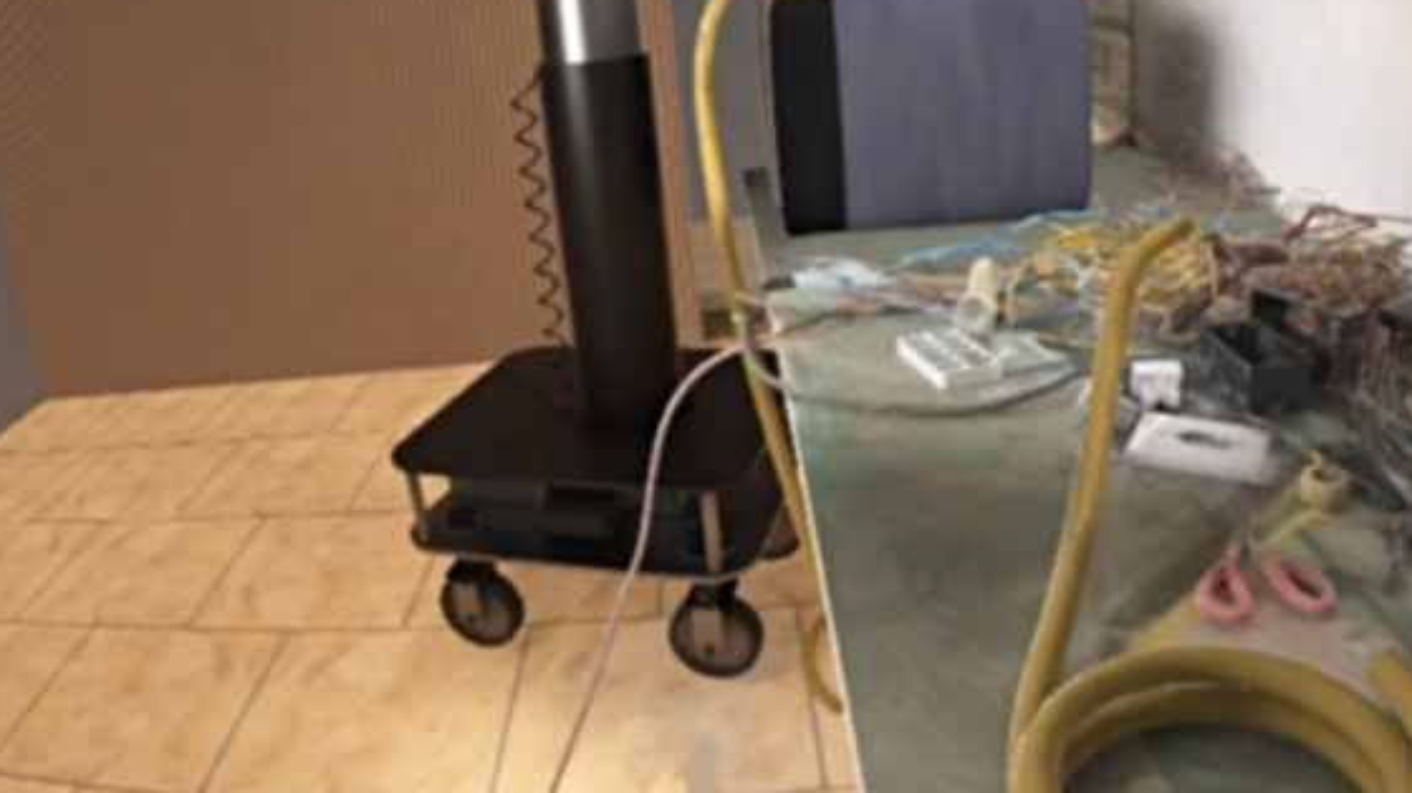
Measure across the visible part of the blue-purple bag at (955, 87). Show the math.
Physical size ≈ 47.4 cm
Endpoints: (760, 101), (1091, 78)
Apparent size = √((1091 - 760)² + (101 - 78)²) = 332 px
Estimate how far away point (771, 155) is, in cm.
148.4
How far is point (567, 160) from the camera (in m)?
1.442
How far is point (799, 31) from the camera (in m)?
1.268
